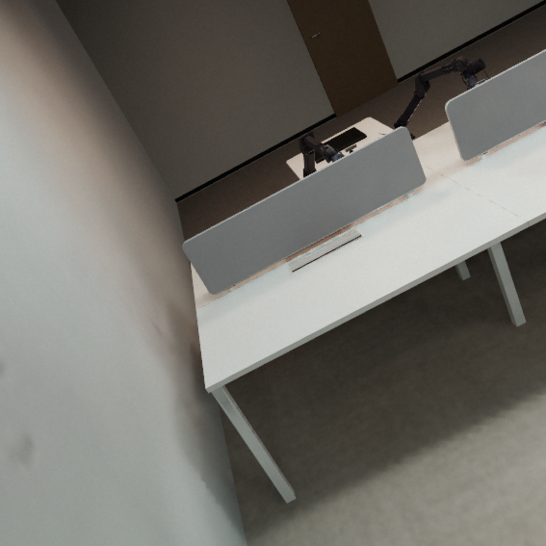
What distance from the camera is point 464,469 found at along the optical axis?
235.2 centimetres

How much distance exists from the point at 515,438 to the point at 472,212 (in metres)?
0.951

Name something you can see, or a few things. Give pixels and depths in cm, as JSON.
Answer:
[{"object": "cable hatch", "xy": [300, 261], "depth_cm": 284.1}]

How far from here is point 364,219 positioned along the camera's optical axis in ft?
9.554

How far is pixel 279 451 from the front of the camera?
2.928 meters

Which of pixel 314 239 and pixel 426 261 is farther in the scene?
pixel 314 239

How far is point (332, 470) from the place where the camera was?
2.664m

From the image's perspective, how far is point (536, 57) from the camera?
106.75 inches

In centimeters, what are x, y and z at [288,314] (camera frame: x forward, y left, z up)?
(247.2, -6.6, -17.6)

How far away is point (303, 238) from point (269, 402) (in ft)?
3.347

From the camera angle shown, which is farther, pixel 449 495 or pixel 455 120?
pixel 455 120

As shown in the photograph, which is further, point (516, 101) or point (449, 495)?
point (516, 101)

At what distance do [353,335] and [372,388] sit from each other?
0.514 m

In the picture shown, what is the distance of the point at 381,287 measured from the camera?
2.316m

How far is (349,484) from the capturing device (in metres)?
2.551

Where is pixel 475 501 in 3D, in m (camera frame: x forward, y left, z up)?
(2.214, -0.774, -0.873)

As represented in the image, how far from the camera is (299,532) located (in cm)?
246.1

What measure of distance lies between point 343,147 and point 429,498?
2.361 m
